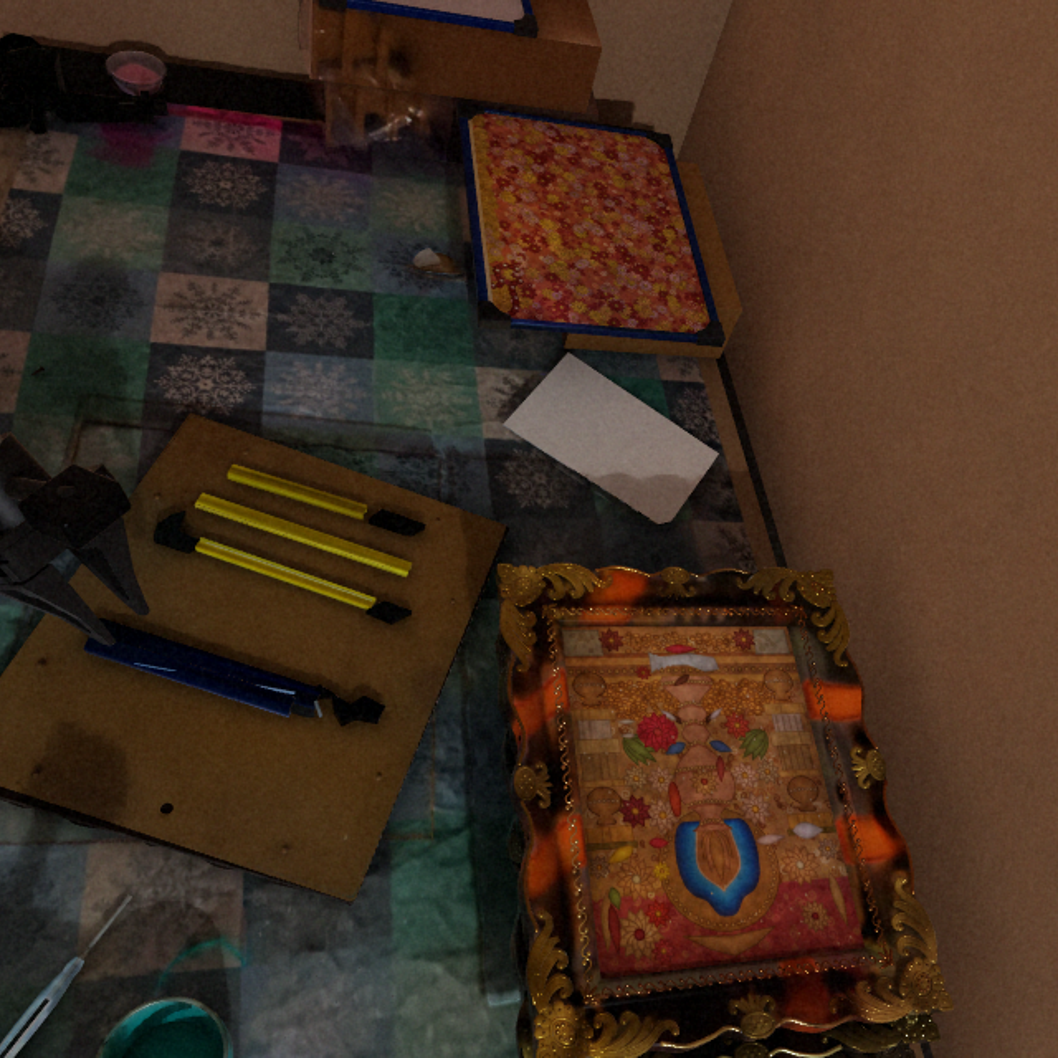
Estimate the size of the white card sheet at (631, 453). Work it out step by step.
Physical size ≈ 19.0 cm
Endpoints: (534, 388), (690, 492)
Size in the image = √((690 − 534)² + (492 − 388)²) = 187 px
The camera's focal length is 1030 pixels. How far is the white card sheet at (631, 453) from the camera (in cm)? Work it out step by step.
Depth = focal length × physical size / size in the image = 1030 × 19.0 / 187 = 104.7 cm
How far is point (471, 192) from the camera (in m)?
1.063
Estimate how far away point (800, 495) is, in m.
1.090
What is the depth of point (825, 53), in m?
1.058
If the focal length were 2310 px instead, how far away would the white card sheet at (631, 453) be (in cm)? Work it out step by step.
Depth = focal length × physical size / size in the image = 2310 × 19.0 / 187 = 234.7 cm
